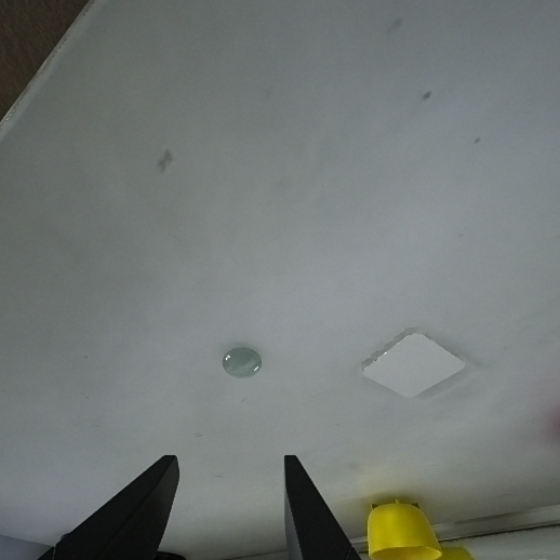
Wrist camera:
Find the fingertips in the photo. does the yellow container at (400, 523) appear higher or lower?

lower

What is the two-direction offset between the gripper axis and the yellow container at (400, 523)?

4.6 inches to the right, then 6.8 inches down

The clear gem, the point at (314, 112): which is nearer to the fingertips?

the clear gem

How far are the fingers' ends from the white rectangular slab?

approximately 3.9 inches

